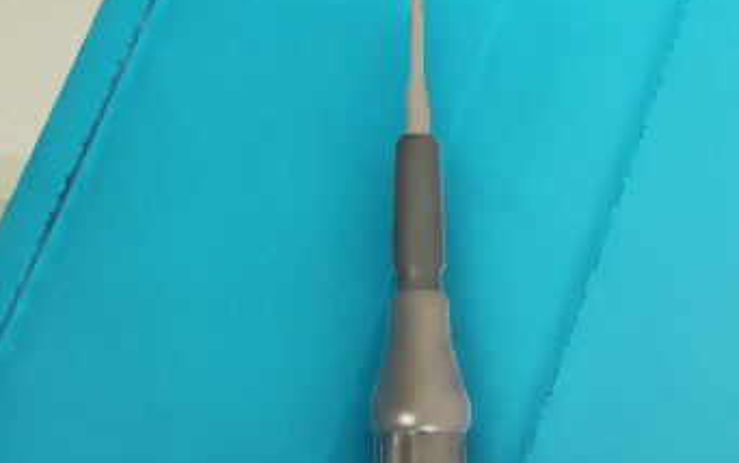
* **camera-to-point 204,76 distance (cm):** 14
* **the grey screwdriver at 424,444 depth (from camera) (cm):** 12
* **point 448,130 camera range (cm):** 14
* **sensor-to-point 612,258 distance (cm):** 14
